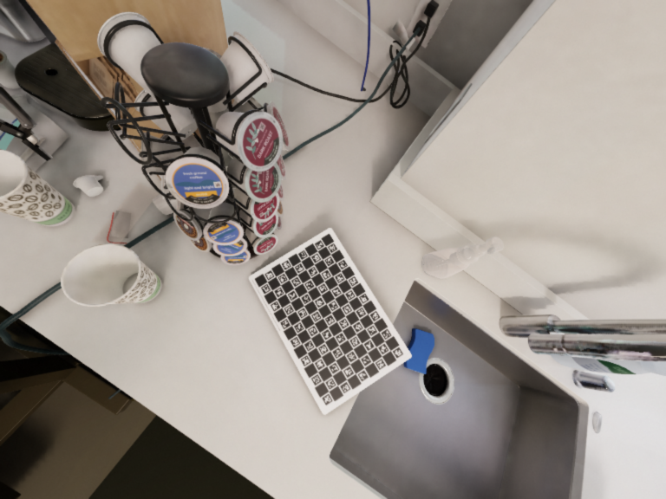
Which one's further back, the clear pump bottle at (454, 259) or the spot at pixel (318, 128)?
the spot at pixel (318, 128)
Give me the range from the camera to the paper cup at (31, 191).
34.9 cm
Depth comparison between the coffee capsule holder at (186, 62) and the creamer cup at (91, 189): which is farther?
the creamer cup
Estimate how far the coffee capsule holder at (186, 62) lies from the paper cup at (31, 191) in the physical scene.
37.5 cm
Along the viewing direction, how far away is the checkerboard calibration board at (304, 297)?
46.3 cm
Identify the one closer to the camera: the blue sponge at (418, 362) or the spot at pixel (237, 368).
the spot at pixel (237, 368)
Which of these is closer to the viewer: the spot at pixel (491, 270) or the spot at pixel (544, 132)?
the spot at pixel (544, 132)
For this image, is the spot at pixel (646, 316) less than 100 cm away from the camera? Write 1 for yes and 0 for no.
1
